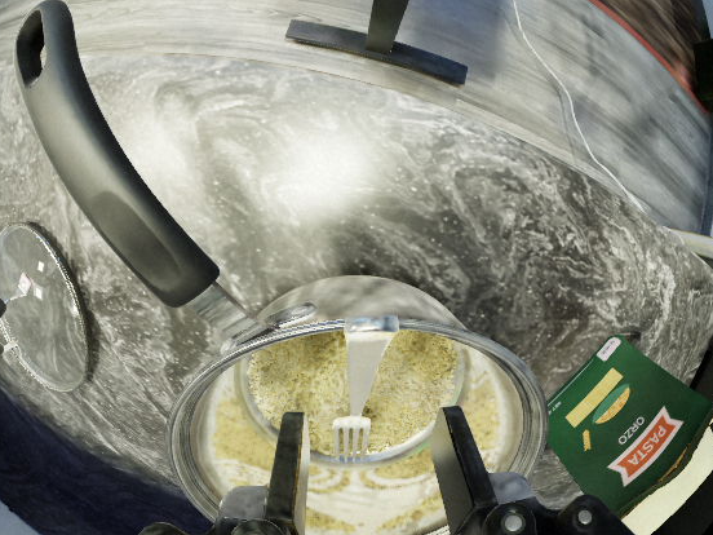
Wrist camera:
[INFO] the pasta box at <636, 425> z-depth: 145 mm
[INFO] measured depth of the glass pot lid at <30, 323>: 159 mm
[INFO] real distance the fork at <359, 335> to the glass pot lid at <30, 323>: 283 mm
